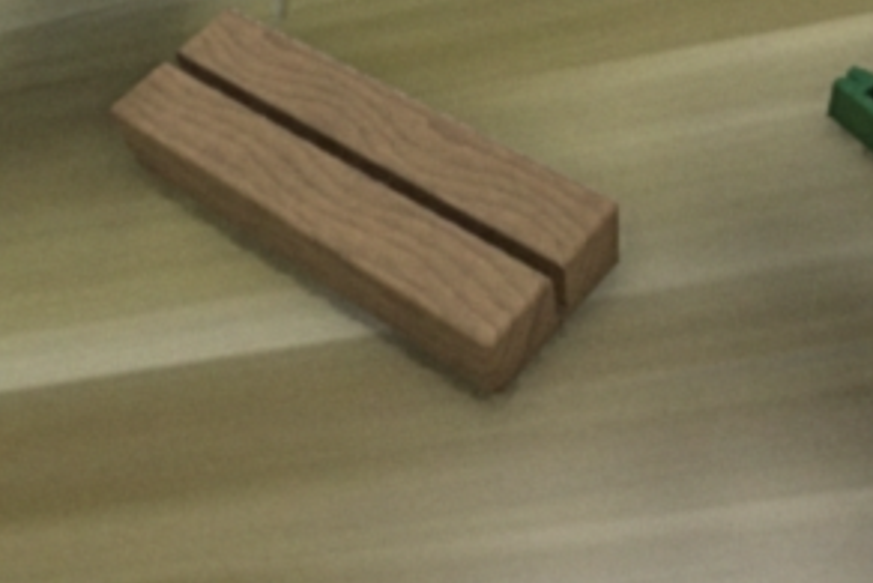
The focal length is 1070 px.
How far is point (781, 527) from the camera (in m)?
0.224
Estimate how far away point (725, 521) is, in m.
0.227
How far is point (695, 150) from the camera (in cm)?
28.4
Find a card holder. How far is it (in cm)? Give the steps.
Pixel: (237, 147)
Opposite edges: (308, 272), (419, 101)
Span in the image = sqrt((419 - 308)^2 + (272 - 101)^2) = 204 px
Physical span ≈ 5.3 cm
Distance = focal length * physical span / span in the image = 1070 * 5.3 / 204 = 27.8 cm
